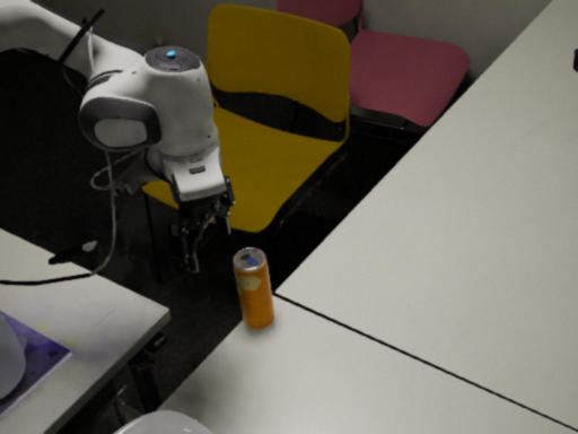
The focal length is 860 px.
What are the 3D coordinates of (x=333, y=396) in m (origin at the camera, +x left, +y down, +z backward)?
(-0.072, 0.291, -1.406)

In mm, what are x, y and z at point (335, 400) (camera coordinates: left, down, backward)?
(-76, 297, -1398)

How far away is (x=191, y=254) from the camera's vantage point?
1.275 meters

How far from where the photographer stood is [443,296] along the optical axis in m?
1.553

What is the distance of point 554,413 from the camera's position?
1343 millimetres

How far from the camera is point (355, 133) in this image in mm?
3238

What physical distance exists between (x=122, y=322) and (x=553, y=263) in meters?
0.793

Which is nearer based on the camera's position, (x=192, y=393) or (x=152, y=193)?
(x=192, y=393)

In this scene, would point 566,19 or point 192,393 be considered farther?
point 566,19

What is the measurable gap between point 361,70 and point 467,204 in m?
1.102

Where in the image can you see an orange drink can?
[254,277]

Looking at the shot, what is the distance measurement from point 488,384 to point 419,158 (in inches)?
24.40

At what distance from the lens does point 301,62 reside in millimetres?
2424

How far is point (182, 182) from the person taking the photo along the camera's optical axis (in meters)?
1.165

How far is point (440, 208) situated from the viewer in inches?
68.42

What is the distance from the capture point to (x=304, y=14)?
266.1 cm

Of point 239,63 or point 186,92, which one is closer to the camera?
point 186,92

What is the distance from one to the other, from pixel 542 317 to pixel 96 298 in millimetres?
801

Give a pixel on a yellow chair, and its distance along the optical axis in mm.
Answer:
(259,182), 2340 mm
